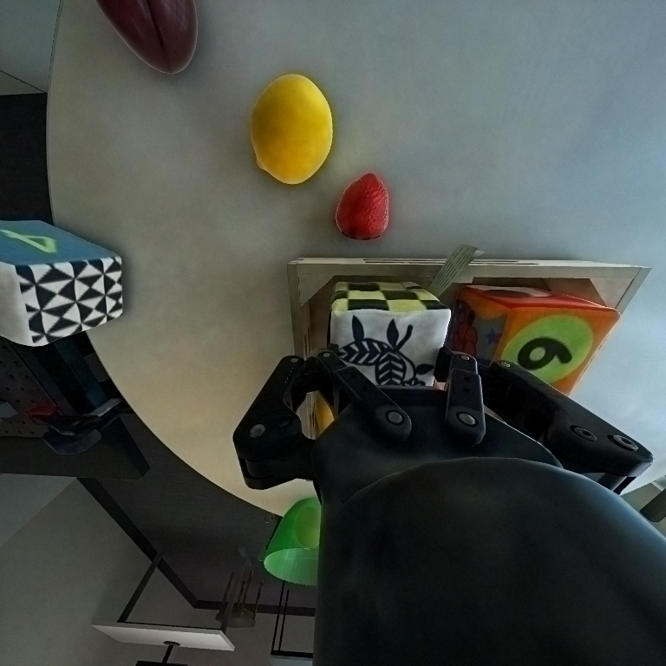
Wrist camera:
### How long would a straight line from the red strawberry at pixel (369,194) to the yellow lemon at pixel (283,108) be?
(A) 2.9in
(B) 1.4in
(A)

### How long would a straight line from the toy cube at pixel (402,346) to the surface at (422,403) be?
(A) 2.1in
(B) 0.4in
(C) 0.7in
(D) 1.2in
(A)

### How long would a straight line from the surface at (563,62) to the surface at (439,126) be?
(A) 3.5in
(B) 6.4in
(A)

